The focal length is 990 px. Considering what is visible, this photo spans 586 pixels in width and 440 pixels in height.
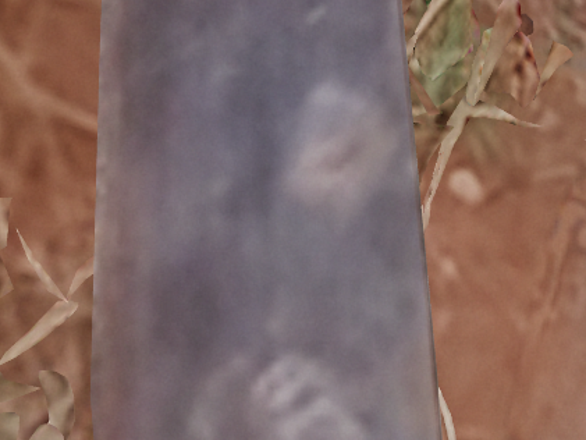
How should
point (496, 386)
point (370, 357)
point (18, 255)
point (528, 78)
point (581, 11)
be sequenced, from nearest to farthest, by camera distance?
point (370, 357), point (18, 255), point (496, 386), point (528, 78), point (581, 11)

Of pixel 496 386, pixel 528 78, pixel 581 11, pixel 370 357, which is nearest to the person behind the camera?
pixel 370 357

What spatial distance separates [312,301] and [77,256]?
0.177 meters

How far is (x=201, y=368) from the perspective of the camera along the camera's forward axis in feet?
0.337

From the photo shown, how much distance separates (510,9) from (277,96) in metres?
0.231

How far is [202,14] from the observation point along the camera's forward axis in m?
0.121

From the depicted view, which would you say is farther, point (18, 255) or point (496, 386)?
point (496, 386)

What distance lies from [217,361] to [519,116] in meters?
0.268

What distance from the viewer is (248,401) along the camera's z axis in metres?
0.100

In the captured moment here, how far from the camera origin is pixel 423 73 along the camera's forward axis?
1.034ft

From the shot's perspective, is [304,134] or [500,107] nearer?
[304,134]

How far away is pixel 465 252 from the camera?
0.332m

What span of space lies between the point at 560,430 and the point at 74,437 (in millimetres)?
162

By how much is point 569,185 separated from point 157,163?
0.868 feet

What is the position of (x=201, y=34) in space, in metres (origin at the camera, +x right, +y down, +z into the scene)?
(-0.011, -0.022, 0.120)

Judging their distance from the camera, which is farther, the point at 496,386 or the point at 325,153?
the point at 496,386

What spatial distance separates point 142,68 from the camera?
12.0 cm

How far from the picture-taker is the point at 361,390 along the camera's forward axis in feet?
0.323

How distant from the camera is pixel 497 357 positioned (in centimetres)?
32.2

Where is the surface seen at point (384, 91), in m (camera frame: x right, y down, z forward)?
(0.010, -0.014, 0.112)

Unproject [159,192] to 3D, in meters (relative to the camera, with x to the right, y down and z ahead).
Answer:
(-0.015, -0.003, 0.112)

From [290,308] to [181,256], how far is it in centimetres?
1.4

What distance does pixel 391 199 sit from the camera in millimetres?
106
